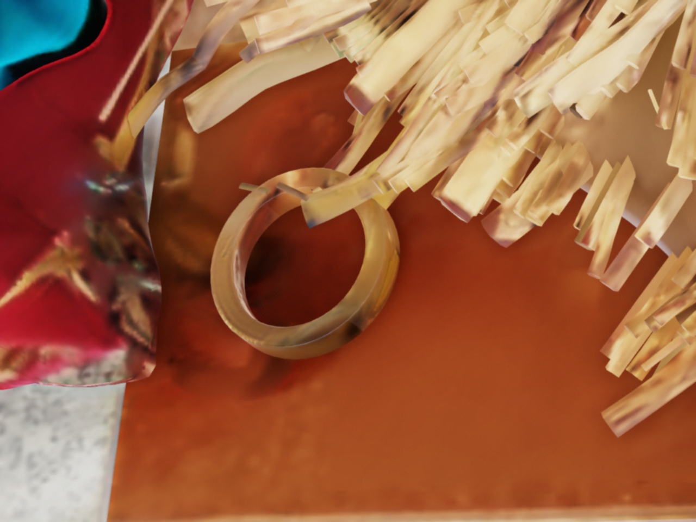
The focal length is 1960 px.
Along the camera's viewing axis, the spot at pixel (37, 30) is 0.946 m out.
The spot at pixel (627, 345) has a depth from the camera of 0.809 m.
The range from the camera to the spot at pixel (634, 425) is 0.794 m.
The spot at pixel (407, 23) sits 0.878 m from the camera.
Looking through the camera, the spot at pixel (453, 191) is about 0.850 m away.
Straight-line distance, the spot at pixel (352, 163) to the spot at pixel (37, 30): 0.170 m.
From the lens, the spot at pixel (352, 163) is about 0.904 m away.
